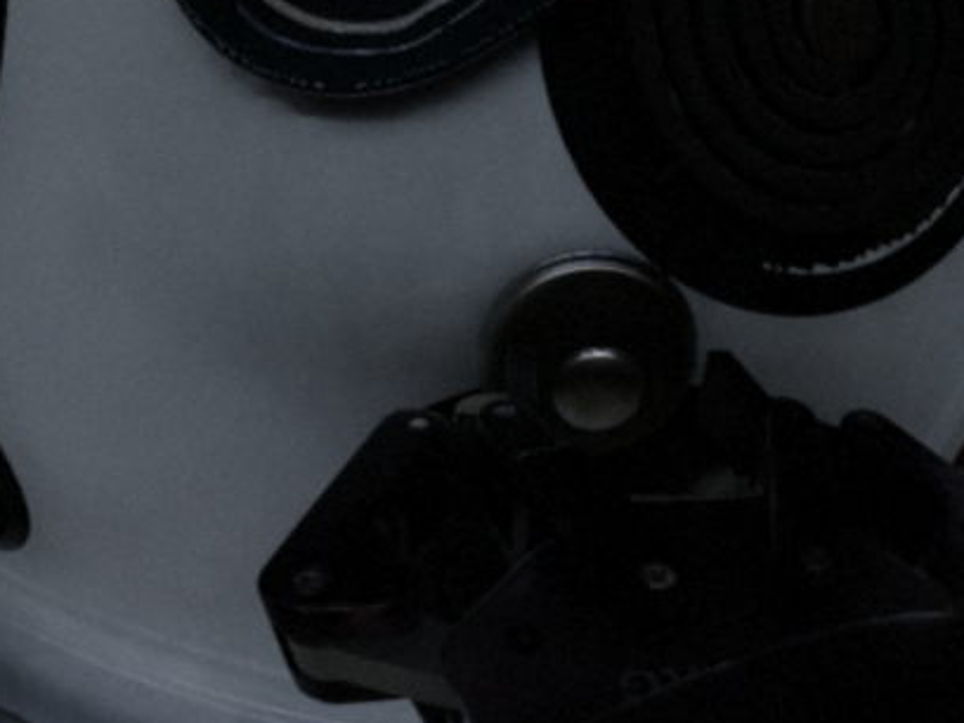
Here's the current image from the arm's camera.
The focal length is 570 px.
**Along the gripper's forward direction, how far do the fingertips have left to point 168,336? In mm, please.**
22 millimeters

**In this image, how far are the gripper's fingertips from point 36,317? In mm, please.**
240 millimeters

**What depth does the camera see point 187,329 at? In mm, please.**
189 millimeters

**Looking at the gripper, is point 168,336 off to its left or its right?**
left

